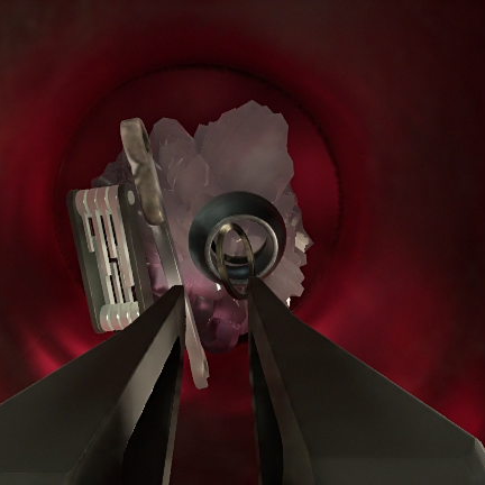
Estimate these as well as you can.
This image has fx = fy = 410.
The lateral move that lines the hand up with the small metal lever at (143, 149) is 3 cm left.
The side-to-side move that centers the gripper on the black tapered ring at (199, 236) is 1 cm left.
The thin spacer ring at (230, 293) is at a depth of 17 cm.
I can touch the spot at (247, 140) with my fingertips by moving 1 cm right, 2 cm up and 10 cm forward.
From where the picture was taken, the spot at (46, 102) is about 17 cm away.
